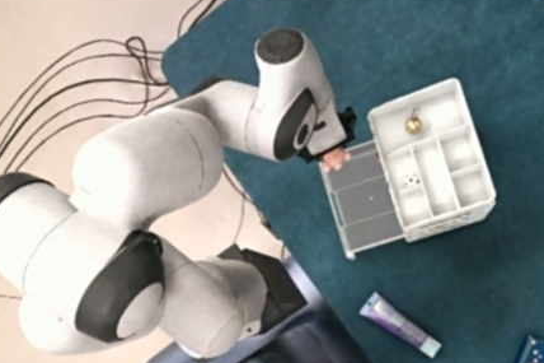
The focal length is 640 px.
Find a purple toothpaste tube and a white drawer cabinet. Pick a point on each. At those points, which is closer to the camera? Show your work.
Purple toothpaste tube: at (390, 315), depth ≈ 125.2 cm
White drawer cabinet: at (464, 171), depth ≈ 104.3 cm
Comparison: 104.3 < 125.2
Closer to the camera: white drawer cabinet
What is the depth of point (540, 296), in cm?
122.6
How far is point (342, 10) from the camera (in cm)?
132.5
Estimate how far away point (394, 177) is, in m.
1.093
